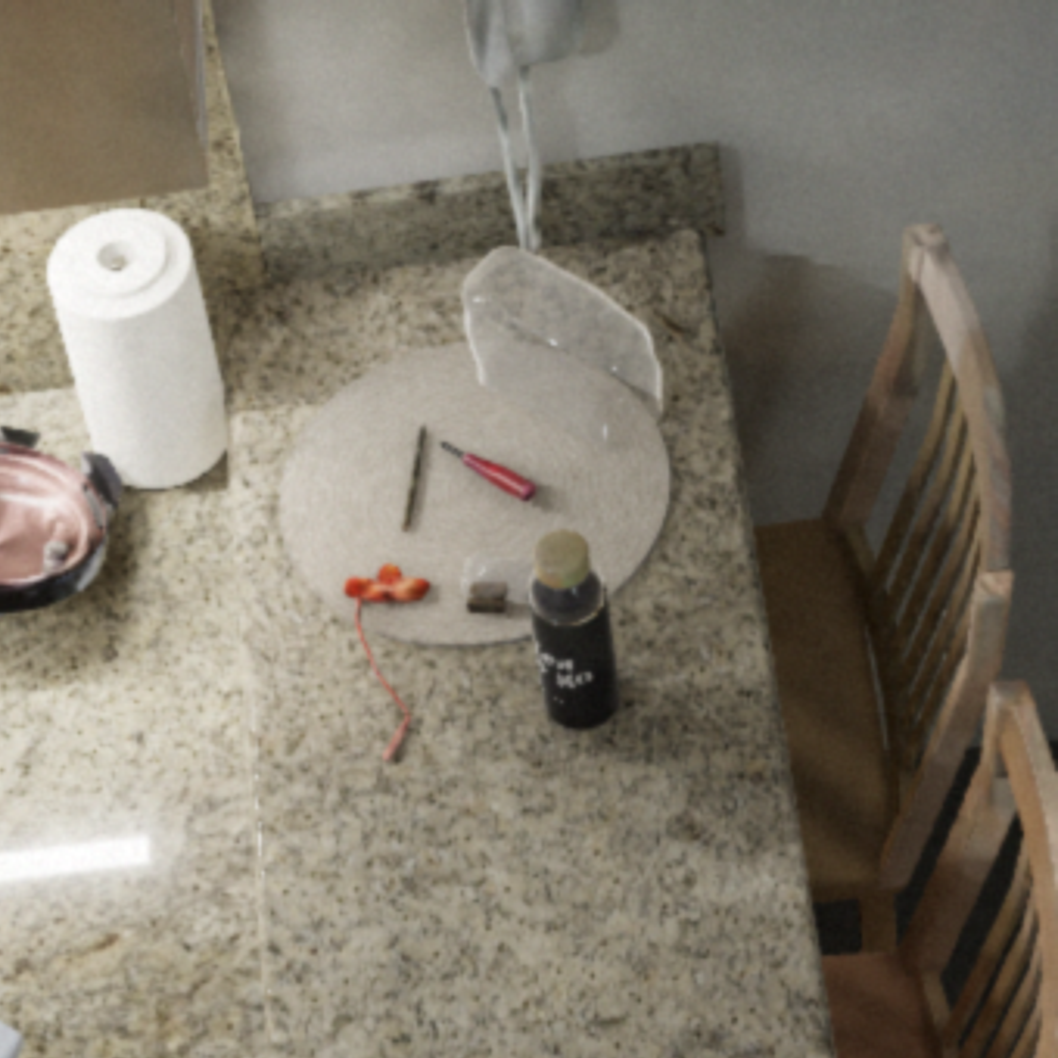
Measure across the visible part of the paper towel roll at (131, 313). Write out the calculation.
Physical span ≈ 29.7 cm
Opposite edges: (106, 211), (174, 484)
Span in the image = sqrt((174 - 106)^2 + (484 - 211)^2) = 281 px
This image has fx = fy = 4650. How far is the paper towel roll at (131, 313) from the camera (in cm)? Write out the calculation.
Distance = focal length * physical span / span in the image = 4650 * 29.7 / 281 = 491.5 cm
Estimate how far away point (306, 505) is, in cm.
453.4
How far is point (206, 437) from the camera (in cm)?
469.4
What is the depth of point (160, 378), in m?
4.592
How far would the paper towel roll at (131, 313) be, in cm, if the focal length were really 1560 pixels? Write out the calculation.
Distance = focal length * physical span / span in the image = 1560 * 29.7 / 281 = 164.9 cm
